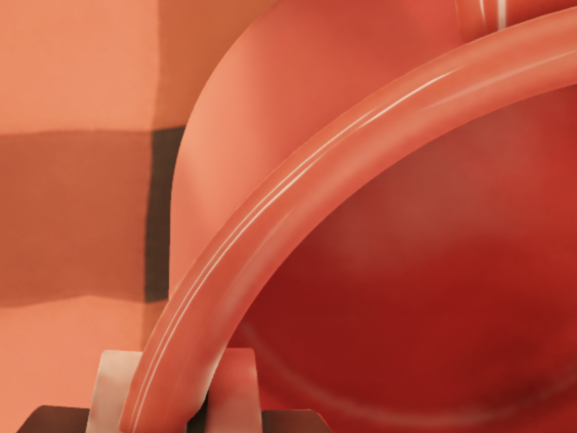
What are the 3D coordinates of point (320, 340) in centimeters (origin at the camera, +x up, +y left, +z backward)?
(-1.9, -0.5, -17.7)

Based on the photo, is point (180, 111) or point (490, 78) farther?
point (180, 111)

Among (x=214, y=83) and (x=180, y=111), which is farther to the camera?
(x=180, y=111)

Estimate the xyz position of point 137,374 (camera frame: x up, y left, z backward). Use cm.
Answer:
(-1.3, 1.2, -9.0)

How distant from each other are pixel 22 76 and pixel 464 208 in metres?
0.109

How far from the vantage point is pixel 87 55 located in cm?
23.8

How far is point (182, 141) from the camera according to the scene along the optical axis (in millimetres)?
160

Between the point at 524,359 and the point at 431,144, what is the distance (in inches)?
1.55

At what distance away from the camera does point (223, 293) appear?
0.290ft

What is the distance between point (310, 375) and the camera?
0.588 ft

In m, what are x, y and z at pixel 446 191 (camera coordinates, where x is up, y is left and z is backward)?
(0.004, -0.023, -0.170)

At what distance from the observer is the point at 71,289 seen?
10.03 inches

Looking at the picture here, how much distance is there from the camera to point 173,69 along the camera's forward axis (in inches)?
9.48

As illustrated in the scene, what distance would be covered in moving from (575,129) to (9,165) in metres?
0.127

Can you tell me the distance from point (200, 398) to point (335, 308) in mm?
82

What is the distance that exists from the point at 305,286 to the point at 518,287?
3.3 centimetres

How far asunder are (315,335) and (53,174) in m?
0.092

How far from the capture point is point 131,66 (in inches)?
9.43

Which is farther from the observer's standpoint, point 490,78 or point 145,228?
point 145,228

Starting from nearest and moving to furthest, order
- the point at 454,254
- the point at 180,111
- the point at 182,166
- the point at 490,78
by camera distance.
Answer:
1. the point at 490,78
2. the point at 182,166
3. the point at 454,254
4. the point at 180,111

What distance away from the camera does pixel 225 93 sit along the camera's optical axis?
0.142 metres

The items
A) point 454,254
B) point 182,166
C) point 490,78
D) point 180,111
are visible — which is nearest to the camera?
point 490,78

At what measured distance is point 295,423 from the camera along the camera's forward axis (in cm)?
10.3
